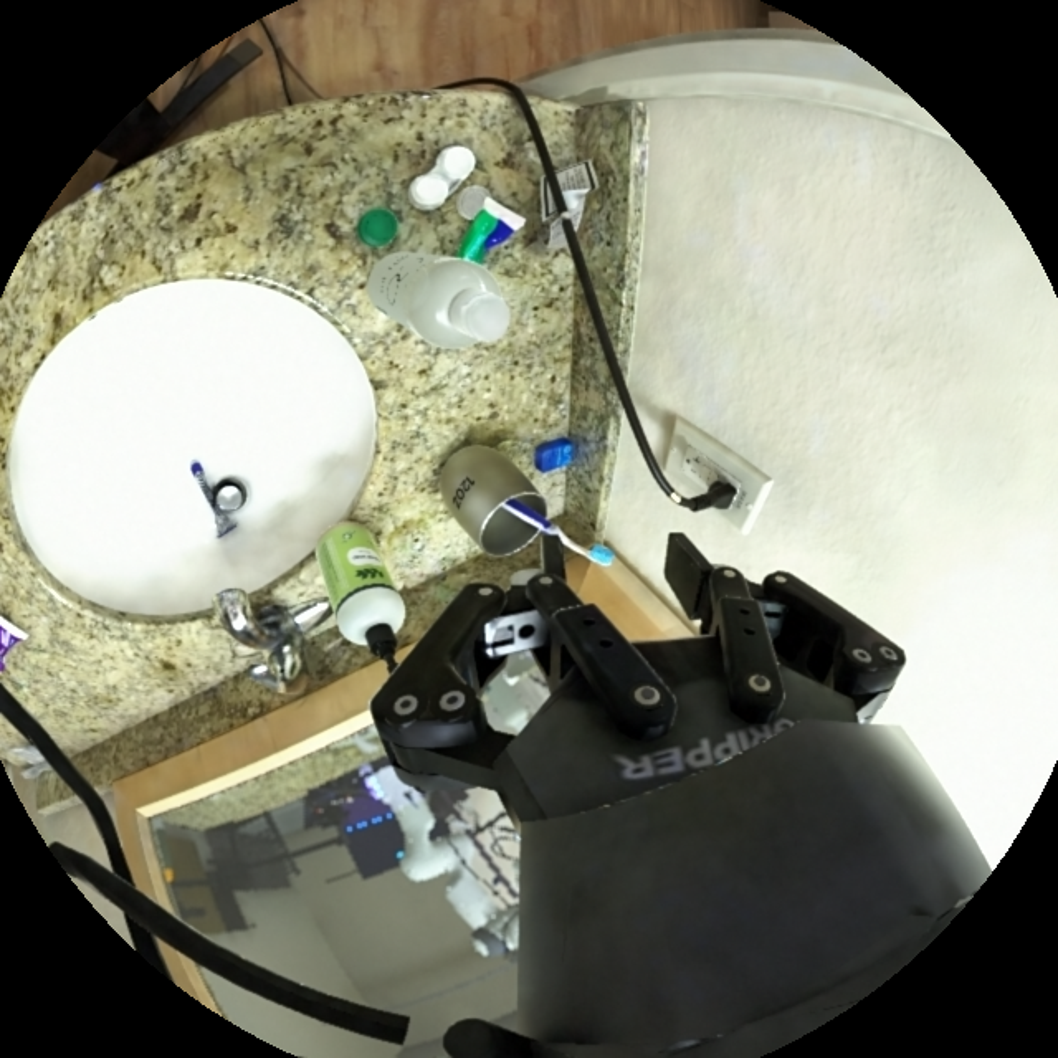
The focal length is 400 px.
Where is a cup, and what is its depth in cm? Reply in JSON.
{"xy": [471, 500], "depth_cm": 36.9}
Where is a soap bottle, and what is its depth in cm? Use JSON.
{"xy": [372, 599], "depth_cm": 32.7}
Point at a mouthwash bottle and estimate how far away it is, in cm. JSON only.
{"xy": [399, 290], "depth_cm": 20.4}
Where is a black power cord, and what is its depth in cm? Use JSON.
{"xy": [726, 491], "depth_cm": 32.3}
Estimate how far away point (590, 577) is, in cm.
52.9
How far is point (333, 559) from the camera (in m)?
0.357
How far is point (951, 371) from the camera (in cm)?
12.7
